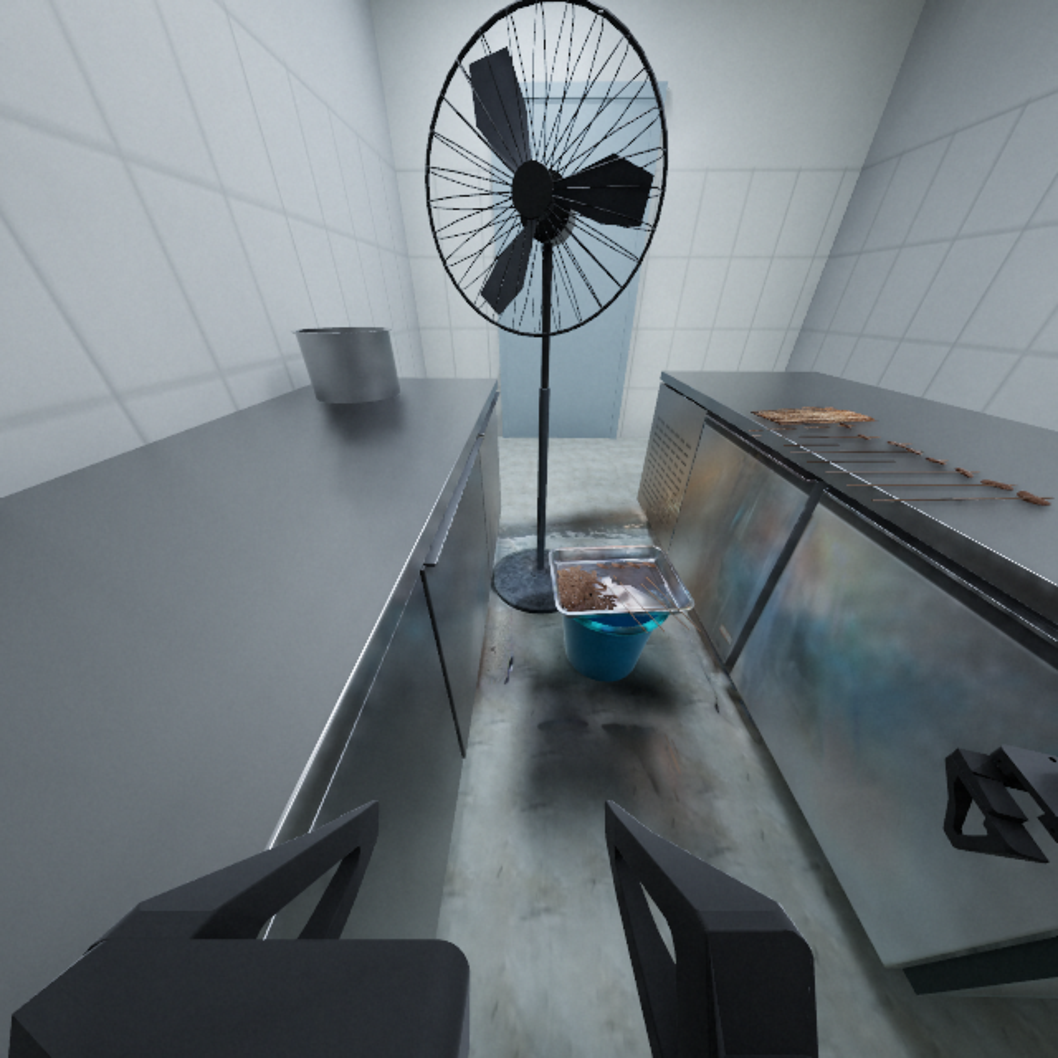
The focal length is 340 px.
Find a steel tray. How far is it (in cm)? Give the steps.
Position in the image: (685, 600)
Opposite edges: (552, 583), (680, 579)
Size in the image = sqrt((680 - 552)^2 + (583 - 579)^2) = 128 px
Real size: about 39.5 cm
Distance from the camera = focal length * real size / size in the image = 340 * 39.5 / 128 = 104.9 cm
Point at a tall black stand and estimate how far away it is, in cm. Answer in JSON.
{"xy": [622, 199], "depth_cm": 74.9}
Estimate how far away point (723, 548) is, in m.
1.107
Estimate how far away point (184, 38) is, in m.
0.897
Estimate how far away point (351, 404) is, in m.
1.105
